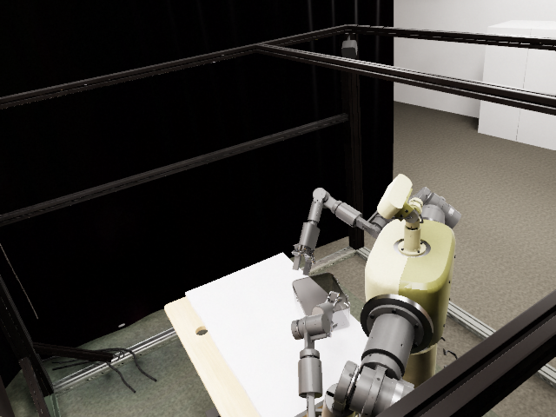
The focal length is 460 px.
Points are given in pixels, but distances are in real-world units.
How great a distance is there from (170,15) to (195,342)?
1.647 metres

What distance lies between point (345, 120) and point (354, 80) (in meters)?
0.245

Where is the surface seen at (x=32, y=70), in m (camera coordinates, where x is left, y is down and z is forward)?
(1.139, -0.639, 2.146)

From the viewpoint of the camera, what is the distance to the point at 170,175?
2.691 m

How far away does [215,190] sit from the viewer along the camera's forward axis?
289.8 cm

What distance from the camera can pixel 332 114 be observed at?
306.3 cm

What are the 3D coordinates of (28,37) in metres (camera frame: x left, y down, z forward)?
(1.126, -0.770, 2.086)

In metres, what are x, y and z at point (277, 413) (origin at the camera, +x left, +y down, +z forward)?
(0.001, 0.634, 1.433)

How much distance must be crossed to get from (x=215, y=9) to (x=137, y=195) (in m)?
1.116

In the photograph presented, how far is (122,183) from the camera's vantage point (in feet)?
7.458

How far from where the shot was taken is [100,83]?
206.2 cm

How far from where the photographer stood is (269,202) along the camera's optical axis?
3124mm

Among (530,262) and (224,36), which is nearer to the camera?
(224,36)

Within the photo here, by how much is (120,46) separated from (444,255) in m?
1.935

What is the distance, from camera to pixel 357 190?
122.41 inches

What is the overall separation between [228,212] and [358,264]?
0.984m

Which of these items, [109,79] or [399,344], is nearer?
[399,344]

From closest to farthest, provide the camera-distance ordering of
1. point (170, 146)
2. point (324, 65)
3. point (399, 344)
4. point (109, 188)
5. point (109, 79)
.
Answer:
point (399, 344) < point (324, 65) < point (109, 79) < point (109, 188) < point (170, 146)

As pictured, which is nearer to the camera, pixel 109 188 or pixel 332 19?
pixel 109 188

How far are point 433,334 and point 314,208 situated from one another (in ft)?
2.792

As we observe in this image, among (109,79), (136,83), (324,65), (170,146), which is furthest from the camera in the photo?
(170,146)

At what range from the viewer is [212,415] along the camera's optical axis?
223.8cm

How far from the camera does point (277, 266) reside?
212.3cm
